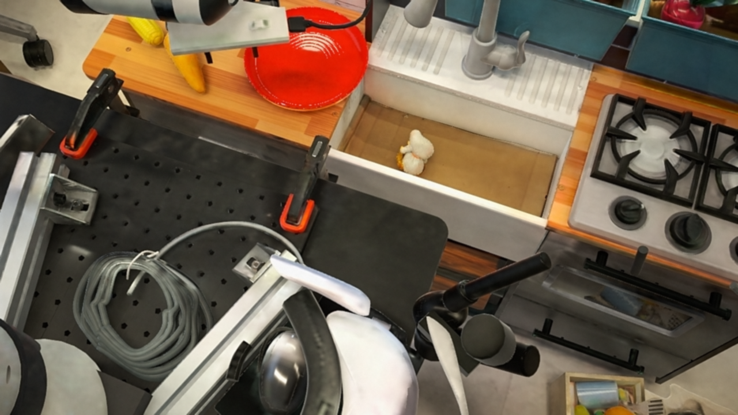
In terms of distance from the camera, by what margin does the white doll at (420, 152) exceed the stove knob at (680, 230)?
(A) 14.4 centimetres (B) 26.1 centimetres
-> A
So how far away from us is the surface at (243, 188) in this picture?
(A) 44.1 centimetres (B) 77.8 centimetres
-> B
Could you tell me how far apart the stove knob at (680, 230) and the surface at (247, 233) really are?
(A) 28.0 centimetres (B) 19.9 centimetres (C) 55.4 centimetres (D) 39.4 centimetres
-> C
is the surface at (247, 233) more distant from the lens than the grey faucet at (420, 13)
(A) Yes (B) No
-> B
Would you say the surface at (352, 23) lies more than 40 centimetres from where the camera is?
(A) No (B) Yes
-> B
